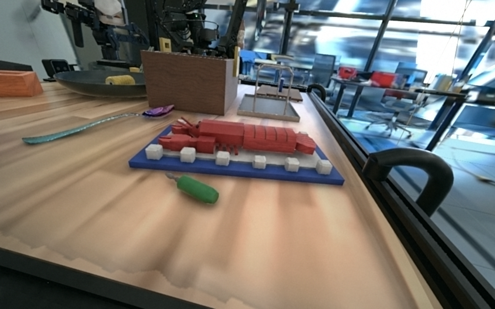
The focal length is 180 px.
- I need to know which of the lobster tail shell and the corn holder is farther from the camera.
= lobster tail shell
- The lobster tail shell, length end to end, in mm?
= 63
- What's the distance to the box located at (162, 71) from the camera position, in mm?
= 345
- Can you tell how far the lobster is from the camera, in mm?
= 215
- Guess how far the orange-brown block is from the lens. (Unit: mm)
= 344
